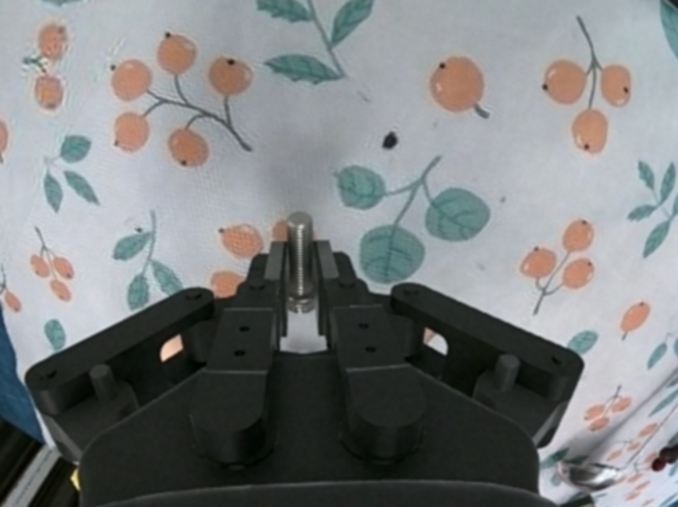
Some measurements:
Figure out the distance from the fingertips to the ladle at [573, 470]. Give it in cm. A rough figure will do. About 30cm.
